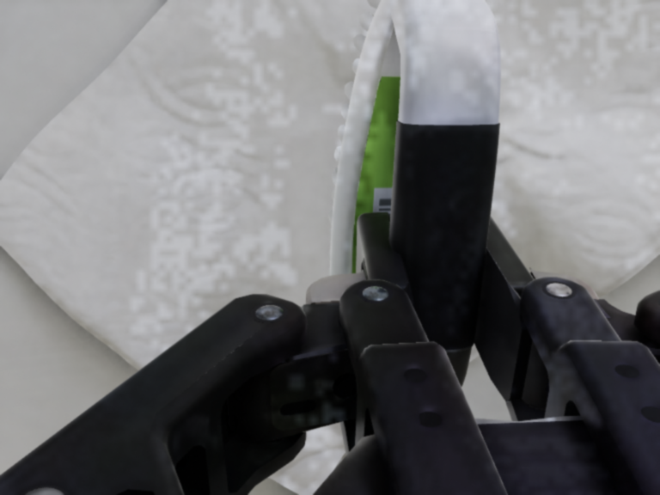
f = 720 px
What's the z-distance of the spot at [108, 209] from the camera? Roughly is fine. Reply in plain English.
That's 10 in.
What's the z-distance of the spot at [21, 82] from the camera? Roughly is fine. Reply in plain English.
That's 10 in.
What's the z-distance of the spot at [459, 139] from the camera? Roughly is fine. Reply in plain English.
That's 5 in.
